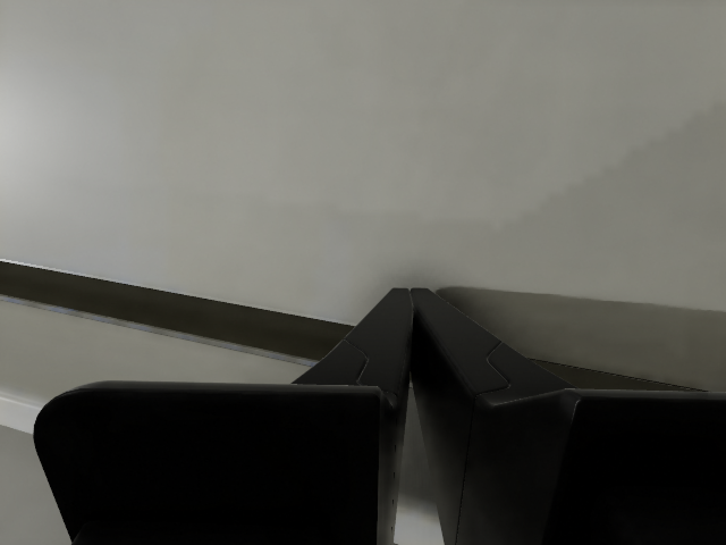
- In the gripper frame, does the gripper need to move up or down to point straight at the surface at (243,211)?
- Move the gripper up.
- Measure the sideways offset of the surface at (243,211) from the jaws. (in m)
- Just about 0.042 m to the left.
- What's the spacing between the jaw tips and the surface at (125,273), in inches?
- My estimate: 3.3 in.
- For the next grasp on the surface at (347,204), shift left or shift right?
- left
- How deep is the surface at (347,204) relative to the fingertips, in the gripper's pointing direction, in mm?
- 10 mm.
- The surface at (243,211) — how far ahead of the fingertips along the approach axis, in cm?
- 1.7 cm ahead.
